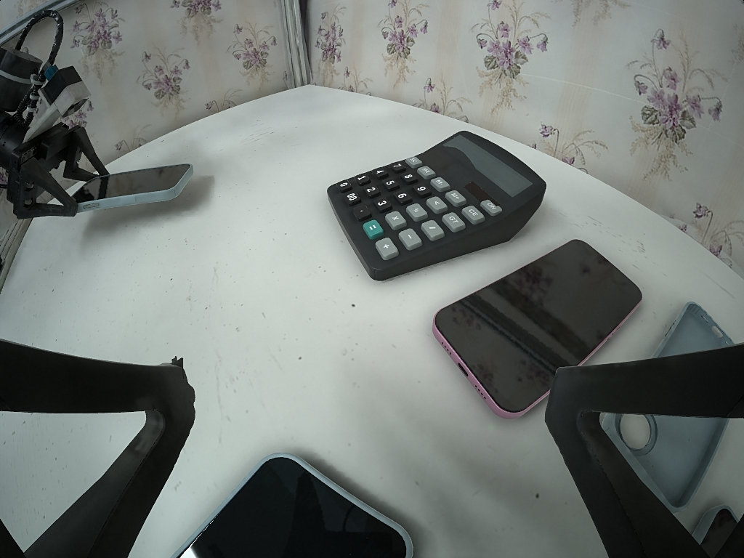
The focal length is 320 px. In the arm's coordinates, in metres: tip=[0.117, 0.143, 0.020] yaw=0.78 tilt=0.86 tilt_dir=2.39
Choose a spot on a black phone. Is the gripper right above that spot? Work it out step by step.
Black phone: at (500, 323)
Where the gripper would land: (378, 464)
Gap right in the image ~ 0.067 m
Gap up in the image ~ 0.066 m
Image right, in the arm's axes = (cos(yaw), sin(yaw)) = (cos(0.78), sin(0.78)) = (0.711, 0.703)
Image up, in the arm's axes = (-sin(yaw), cos(yaw)) = (-0.703, 0.711)
Move = gap right * image right + gap up * image up = 0.067 * (0.711, 0.703) + 0.066 * (-0.703, 0.711) = (0.001, 0.094) m
New position = tip + move = (0.117, 0.143) + (0.001, 0.094) = (0.118, 0.237) m
Distance to move = sqrt(0.001**2 + 0.094**2) = 0.094 m
Lined up (within 0.02 m)? 0.094 >= 0.02, so no
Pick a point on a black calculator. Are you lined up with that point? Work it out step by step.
Black calculator: at (492, 194)
Where the gripper would land: (378, 464)
Gap right in the image ~ 0.085 m
Gap up in the image ~ 0.164 m
Image right, in the arm's axes = (cos(yaw), sin(yaw)) = (cos(0.78), sin(0.78)) = (0.711, 0.703)
Image up, in the arm's axes = (-sin(yaw), cos(yaw)) = (-0.703, 0.711)
Move = gap right * image right + gap up * image up = 0.085 * (0.711, 0.703) + 0.164 * (-0.703, 0.711) = (-0.055, 0.176) m
New position = tip + move = (0.117, 0.143) + (-0.055, 0.176) = (0.062, 0.319) m
Distance to move = sqrt((-0.055)**2 + 0.176**2) = 0.184 m
Lined up (within 0.02 m)? 0.184 >= 0.02, so no
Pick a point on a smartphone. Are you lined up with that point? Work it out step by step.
Smartphone: at (171, 176)
Where the gripper would land: (378, 464)
Gap right in the image ~ -0.206 m
Gap up in the image ~ 0.236 m
Image right, in the arm's axes = (cos(yaw), sin(yaw)) = (cos(0.78), sin(0.78)) = (0.711, 0.703)
Image up, in the arm's axes = (-sin(yaw), cos(yaw)) = (-0.703, 0.711)
Move = gap right * image right + gap up * image up = -0.206 * (0.711, 0.703) + 0.236 * (-0.703, 0.711) = (-0.312, 0.023) m
New position = tip + move = (0.117, 0.143) + (-0.312, 0.023) = (-0.195, 0.166) m
Distance to move = sqrt((-0.312)**2 + 0.023**2) = 0.313 m
Lined up (within 0.02 m)? 0.313 >= 0.02, so no
